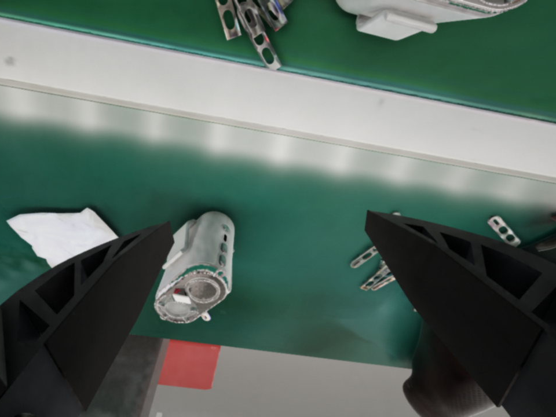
> Guess how far the perforated metal strip seen at (490, 222) is from the lens.
[A] 7.9in
[B] 11.1in
[C] 22.1in
[D] 15.7in
[B]
> Guess how far the point at (227, 220) is from the lens.
[A] 9.6in
[B] 27.2in
[C] 16.1in
[D] 46.0in
[A]
> Guess how far the point at (553, 395) is from the lens.
[A] 2.3in
[B] 1.3in
[A]
> Guess how far the point at (420, 299) is from the lens.
[A] 8.4in
[B] 5.5in
[C] 2.4in
[D] 3.7in
[D]
